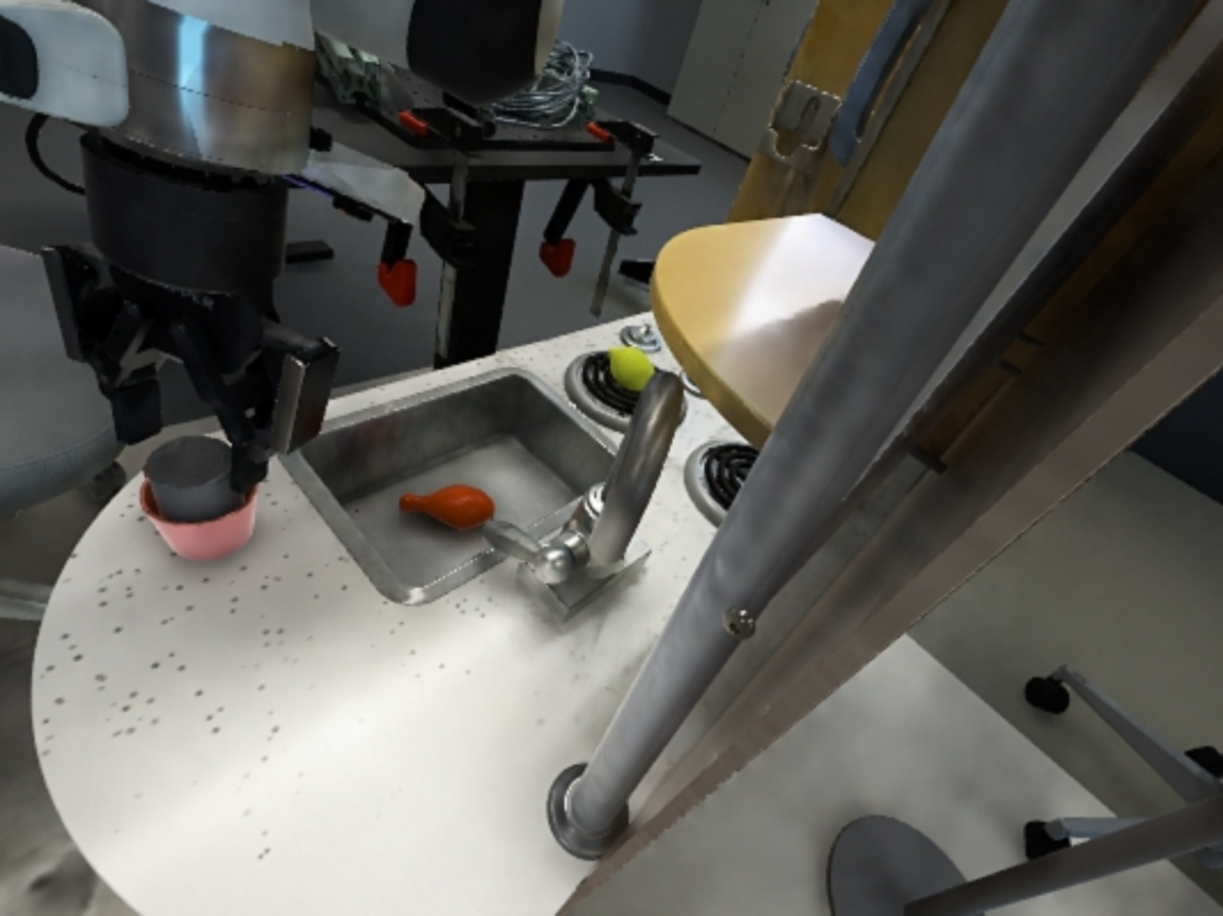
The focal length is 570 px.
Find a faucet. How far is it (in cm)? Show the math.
Position in the image: (657, 407)
Edges: (599, 562), (674, 374)
Apparent span = sqrt((674 - 599)**2 + (562 - 374)**2) = 202 px
Real span ~ 9.7 cm
Distance = focal length * real span / apparent span = 570 * 9.7 / 202 = 27.4 cm
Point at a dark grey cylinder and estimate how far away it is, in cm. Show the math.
Position in the image: (193, 478)
Edges: (182, 436), (205, 520)
Apparent span = sqrt((205 - 182)**2 + (520 - 436)**2) = 87 px
Real span ~ 5.1 cm
Distance = focal length * real span / apparent span = 570 * 5.1 / 87 = 33.4 cm
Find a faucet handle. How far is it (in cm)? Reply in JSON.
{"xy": [556, 563], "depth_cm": 35.7}
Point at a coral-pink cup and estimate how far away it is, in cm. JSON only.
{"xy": [223, 536], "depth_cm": 33.9}
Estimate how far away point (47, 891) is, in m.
0.62
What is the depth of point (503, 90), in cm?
29.7
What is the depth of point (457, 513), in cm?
48.5
